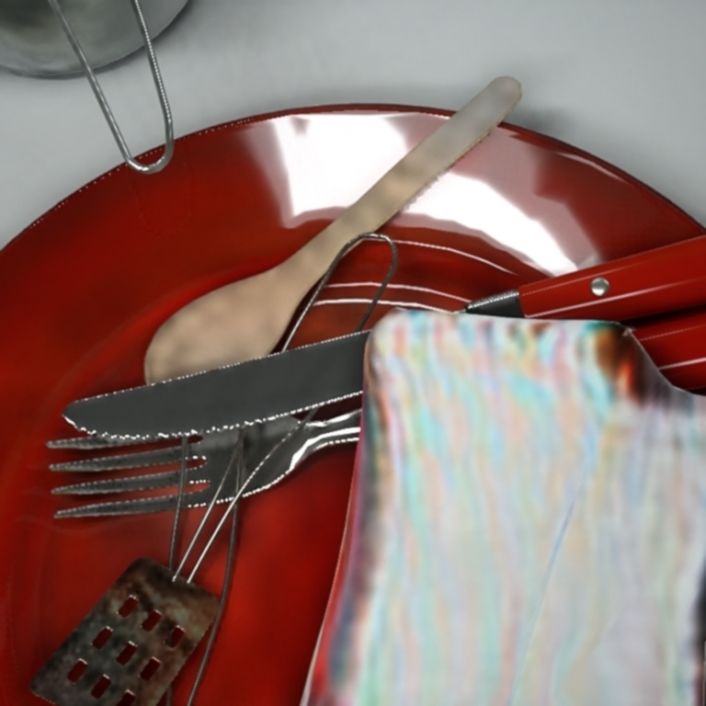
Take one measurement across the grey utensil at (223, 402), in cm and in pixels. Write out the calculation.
Real size: about 1.7 cm
Endpoints: (215, 368), (230, 430)
Size in pixels = sqrt((230 - 215)^2 + (430 - 368)^2) = 64 px
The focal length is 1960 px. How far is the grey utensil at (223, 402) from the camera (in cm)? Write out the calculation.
Distance = focal length * real size / size in pixels = 1960 * 1.7 / 64 = 52.1 cm
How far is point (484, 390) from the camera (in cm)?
47.3
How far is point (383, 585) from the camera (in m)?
0.476
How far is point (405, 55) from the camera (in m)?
0.558
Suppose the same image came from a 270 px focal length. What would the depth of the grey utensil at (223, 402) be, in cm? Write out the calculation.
Distance = focal length * real size / size in pixels = 270 * 1.7 / 64 = 7.2 cm
